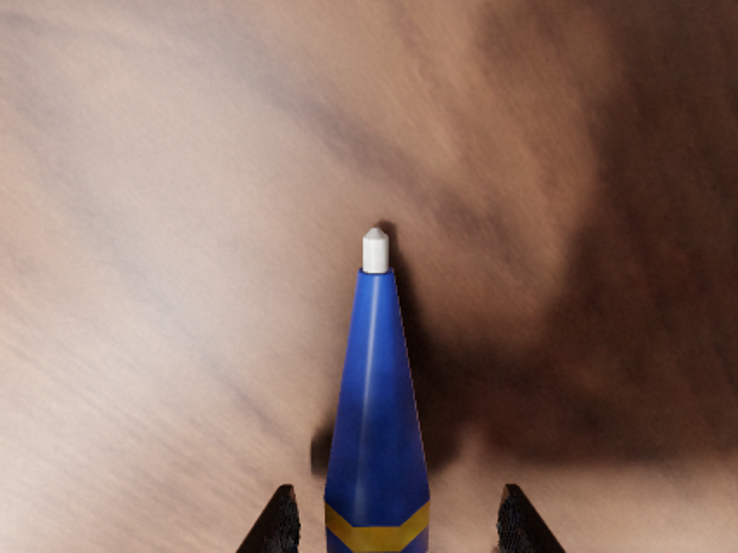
The range from the camera to the umbrella located at (370, 443) is 88 mm.
The z-distance from the camera to the spot at (94, 18) is 72 mm.
The spot at (522, 353) has a depth from the camera of 99 mm.
